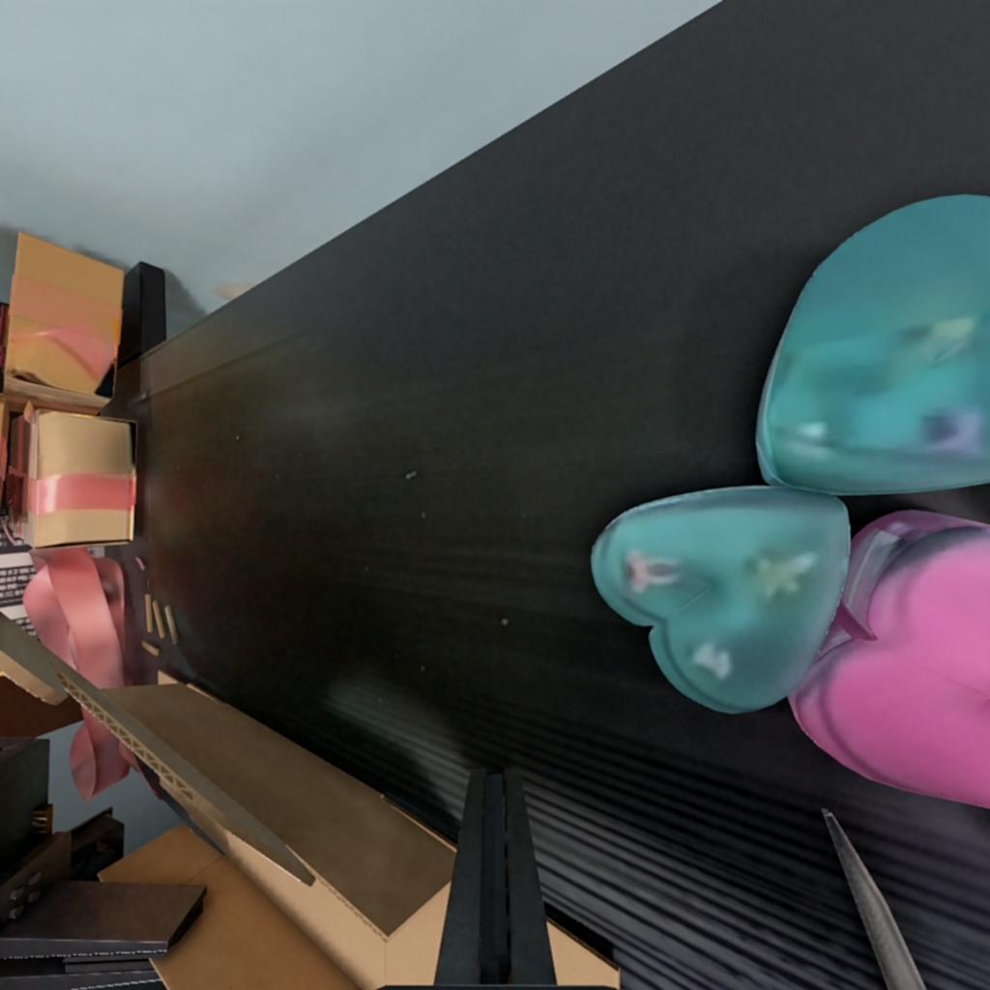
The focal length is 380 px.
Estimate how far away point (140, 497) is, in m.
0.284
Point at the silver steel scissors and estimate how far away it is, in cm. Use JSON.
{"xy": [870, 902], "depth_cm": 7.1}
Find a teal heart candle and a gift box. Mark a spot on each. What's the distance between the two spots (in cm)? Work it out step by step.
Teal heart candle: at (713, 631), depth ~ 6.9 cm
Gift box: at (94, 463), depth ~ 25.2 cm
Offset across the image ~ 31.0 cm
Depth offset = 25.2 - 6.9 = 18.3 cm
Straight-line distance = sqrt(offset across the image**2 + depth offset**2) = sqrt(31.0**2 + 18.3**2) = 36.0 cm
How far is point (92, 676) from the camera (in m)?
0.265
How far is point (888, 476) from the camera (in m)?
0.056
